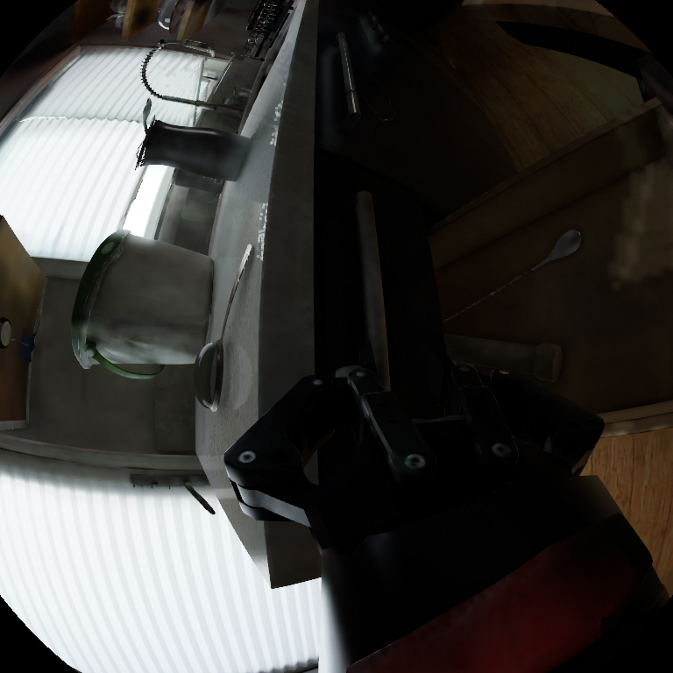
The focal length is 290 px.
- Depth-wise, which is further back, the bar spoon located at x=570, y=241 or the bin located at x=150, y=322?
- The more distant is the bin.
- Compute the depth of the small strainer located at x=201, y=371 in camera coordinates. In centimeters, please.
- 24.3 centimeters or so.
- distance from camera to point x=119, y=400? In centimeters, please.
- Roughly 58.6 centimeters.
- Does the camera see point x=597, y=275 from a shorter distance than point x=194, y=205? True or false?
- true
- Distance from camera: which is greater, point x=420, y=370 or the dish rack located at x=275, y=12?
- Farther: the dish rack located at x=275, y=12
